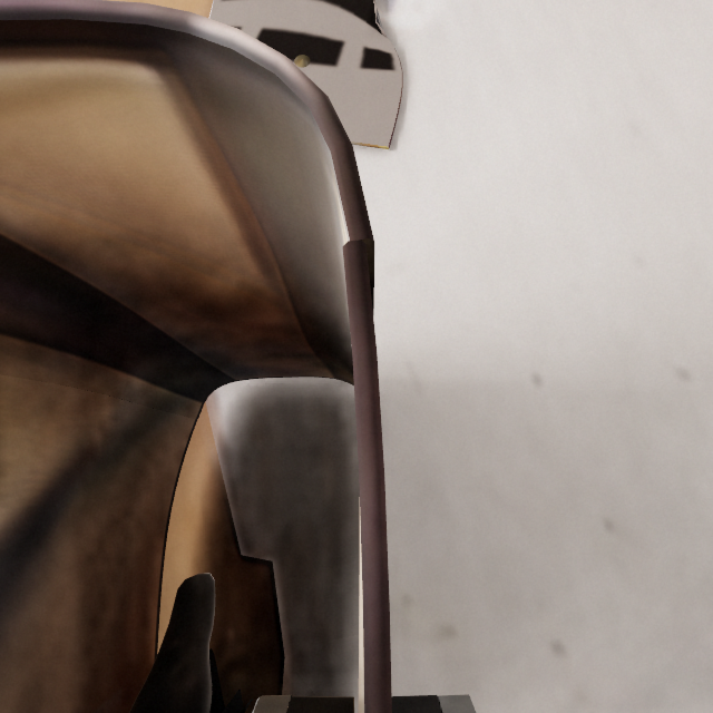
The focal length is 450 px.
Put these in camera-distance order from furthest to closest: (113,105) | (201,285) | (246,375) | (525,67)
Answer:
(525,67) → (246,375) → (201,285) → (113,105)

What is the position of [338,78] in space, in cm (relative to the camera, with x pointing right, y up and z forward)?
(-1.3, 20.2, 33.0)

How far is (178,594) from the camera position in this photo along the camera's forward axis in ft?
0.69

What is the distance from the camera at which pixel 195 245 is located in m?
0.11

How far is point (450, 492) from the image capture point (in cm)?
26.6

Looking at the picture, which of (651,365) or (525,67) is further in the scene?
(525,67)

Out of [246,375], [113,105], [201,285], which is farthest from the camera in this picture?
[246,375]

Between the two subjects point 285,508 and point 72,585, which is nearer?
point 72,585

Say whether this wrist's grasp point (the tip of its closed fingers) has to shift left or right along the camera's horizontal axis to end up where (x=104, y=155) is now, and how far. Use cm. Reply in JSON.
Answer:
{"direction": "left", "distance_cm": 4.6}

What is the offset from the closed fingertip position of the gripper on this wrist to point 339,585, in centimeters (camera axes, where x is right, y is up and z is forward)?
(-1.1, -6.9, 18.5)

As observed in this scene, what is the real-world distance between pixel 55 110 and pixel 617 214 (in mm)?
328

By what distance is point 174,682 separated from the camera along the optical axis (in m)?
0.20

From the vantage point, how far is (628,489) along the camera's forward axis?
26.3 centimetres

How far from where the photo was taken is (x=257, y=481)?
27.1cm

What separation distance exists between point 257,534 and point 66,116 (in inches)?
9.43

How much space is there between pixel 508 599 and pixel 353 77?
0.36 m

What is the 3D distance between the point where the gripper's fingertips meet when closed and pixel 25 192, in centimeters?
11.6

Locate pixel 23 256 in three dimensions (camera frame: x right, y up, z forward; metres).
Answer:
(-0.082, 0.025, 0.112)

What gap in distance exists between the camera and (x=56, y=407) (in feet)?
0.50

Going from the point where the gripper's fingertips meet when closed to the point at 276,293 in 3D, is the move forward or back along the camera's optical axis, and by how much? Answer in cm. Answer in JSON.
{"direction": "forward", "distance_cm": 6.4}

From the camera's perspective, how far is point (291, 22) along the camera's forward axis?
0.34m

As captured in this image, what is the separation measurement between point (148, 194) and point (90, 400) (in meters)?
0.10

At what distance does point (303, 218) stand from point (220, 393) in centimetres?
21.7

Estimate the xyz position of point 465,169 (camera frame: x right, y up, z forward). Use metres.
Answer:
(0.076, 0.130, 0.316)

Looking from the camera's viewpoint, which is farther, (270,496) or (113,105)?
(270,496)

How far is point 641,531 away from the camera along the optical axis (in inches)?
10.15
